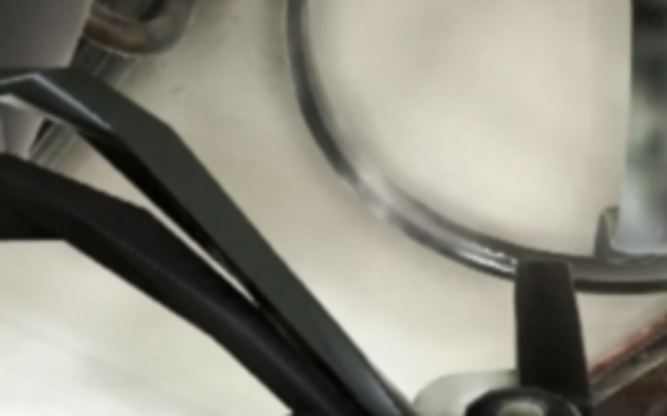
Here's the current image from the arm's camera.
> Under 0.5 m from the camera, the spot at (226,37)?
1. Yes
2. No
1
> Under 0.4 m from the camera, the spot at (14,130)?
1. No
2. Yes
2
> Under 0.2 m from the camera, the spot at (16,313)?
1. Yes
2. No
2
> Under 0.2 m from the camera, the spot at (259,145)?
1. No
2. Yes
1
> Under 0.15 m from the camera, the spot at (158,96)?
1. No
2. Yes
1
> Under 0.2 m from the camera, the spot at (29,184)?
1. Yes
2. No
1
